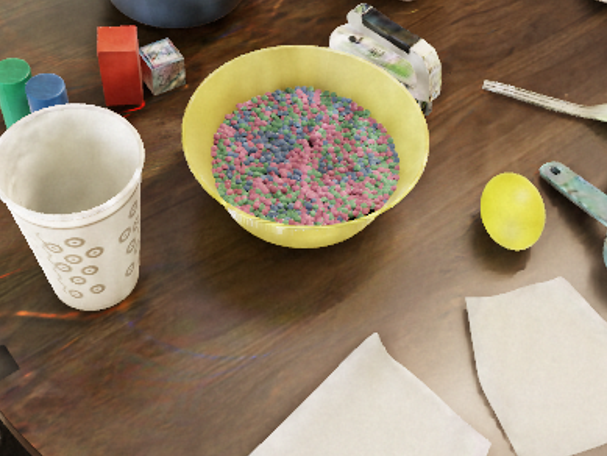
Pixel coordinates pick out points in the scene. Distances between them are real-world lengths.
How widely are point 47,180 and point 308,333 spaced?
201mm

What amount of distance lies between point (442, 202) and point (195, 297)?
203 millimetres

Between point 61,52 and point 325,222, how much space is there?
300 mm

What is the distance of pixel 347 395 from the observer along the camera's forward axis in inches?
23.16

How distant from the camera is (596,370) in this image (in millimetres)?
614

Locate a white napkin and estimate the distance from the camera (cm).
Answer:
(370, 448), 57.4 cm

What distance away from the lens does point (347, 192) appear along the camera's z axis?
653 millimetres

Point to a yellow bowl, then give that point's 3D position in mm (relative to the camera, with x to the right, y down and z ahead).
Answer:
(209, 110), at (-69, -88, 676)

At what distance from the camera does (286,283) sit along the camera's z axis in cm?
64.6

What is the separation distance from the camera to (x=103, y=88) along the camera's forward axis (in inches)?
28.51

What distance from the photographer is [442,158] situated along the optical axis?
2.374 feet

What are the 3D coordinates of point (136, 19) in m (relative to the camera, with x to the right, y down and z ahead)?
(-0.146, -0.183, 0.796)

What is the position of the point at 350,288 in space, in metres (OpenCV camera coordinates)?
(0.033, 0.042, 0.646)

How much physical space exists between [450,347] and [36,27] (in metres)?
0.45

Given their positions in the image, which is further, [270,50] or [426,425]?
[270,50]

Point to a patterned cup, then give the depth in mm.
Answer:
(74,188), 620 mm

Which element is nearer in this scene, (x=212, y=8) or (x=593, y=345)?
(x=593, y=345)

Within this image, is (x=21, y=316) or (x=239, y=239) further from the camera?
(x=239, y=239)

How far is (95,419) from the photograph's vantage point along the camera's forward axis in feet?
1.90

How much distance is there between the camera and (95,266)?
577 millimetres
